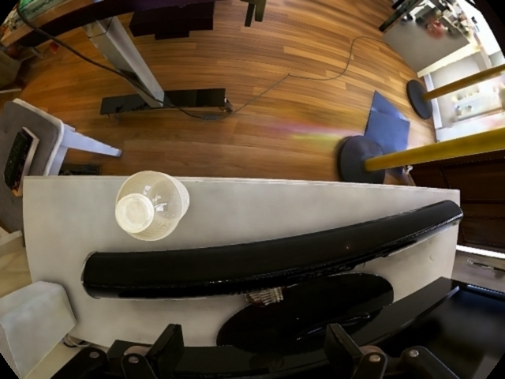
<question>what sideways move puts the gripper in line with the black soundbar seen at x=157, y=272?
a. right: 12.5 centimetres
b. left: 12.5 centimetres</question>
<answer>b</answer>
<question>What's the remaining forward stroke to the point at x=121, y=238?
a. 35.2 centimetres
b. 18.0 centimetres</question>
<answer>b</answer>
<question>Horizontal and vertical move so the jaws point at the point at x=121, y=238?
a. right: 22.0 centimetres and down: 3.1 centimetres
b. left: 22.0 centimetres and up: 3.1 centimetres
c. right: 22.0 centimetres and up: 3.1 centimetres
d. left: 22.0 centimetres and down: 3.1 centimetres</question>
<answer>b</answer>
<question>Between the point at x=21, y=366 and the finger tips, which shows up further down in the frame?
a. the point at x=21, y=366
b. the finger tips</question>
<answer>a</answer>
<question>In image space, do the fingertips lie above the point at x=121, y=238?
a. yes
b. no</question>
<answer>b</answer>
